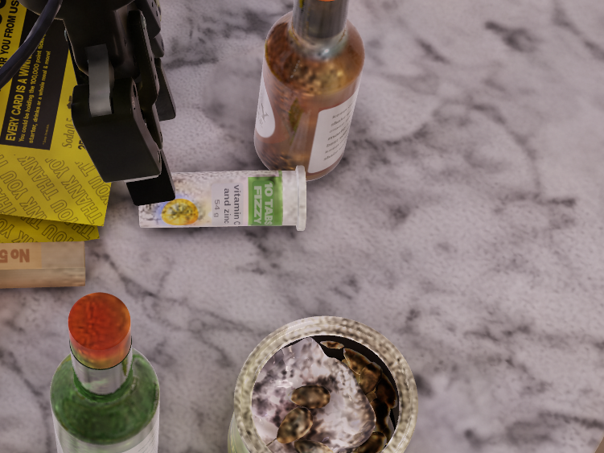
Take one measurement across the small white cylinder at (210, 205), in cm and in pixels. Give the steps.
Actual span ≈ 2.9 cm
Edges: (210, 171), (211, 226)
Apparent span = √((211 - 210)² + (226 - 171)²) = 55 px
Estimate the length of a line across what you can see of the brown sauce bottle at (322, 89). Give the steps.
Actual span ≈ 4.9 cm
Edges: (260, 82), (357, 94)
Apparent span = √((357 - 260)² + (94 - 82)²) = 98 px
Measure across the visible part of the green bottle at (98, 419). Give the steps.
Actual span ≈ 4.7 cm
Edges: (53, 421), (159, 417)
Apparent span = √((159 - 53)² + (421 - 417)²) = 106 px
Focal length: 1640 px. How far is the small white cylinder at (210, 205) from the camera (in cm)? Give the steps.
Depth = focal length · actual span / apparent span = 1640 · 2.9 / 55 = 86.5 cm
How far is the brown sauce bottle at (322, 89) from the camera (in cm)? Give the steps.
Depth = focal length · actual span / apparent span = 1640 · 4.9 / 98 = 82.0 cm
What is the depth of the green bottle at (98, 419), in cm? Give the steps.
Depth = focal length · actual span / apparent span = 1640 · 4.7 / 106 = 72.7 cm
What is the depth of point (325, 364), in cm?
79.4
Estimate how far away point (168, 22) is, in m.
0.916
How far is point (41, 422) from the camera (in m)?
0.817
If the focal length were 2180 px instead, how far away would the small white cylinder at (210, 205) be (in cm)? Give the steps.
Depth = focal length · actual span / apparent span = 2180 · 2.9 / 55 = 114.9 cm
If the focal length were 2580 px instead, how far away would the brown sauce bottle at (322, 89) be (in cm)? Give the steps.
Depth = focal length · actual span / apparent span = 2580 · 4.9 / 98 = 129.0 cm
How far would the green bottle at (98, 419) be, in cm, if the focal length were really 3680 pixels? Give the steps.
Depth = focal length · actual span / apparent span = 3680 · 4.7 / 106 = 163.2 cm
